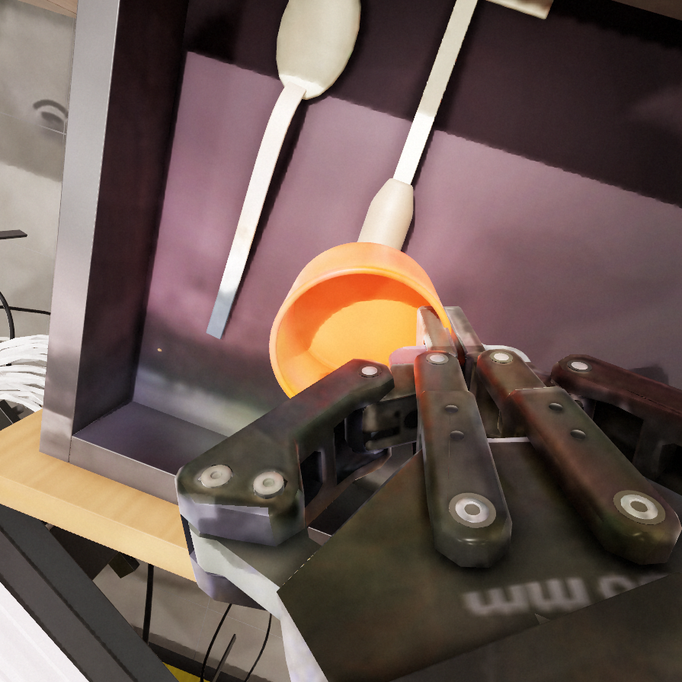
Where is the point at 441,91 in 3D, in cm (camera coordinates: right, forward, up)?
(4.7, 22.3, 11.7)

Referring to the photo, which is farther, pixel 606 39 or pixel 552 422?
pixel 606 39

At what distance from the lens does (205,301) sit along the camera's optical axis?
29.1 cm

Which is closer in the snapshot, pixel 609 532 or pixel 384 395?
pixel 609 532

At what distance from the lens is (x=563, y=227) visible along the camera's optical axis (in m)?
0.237

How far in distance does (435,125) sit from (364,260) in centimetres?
12.7

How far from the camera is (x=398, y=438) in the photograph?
0.125 meters

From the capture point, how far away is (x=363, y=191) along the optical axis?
0.829 feet

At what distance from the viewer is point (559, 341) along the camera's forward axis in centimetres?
25.4

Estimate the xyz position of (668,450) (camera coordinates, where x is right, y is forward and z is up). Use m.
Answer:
(0.076, 0.109, -0.025)

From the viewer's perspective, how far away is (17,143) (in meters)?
1.156

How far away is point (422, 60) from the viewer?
0.229m

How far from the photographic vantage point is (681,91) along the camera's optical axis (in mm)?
210

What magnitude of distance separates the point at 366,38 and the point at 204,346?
190 mm

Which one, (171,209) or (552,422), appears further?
(171,209)

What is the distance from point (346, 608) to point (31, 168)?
1.393 metres

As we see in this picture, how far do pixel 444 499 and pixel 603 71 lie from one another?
0.228 meters
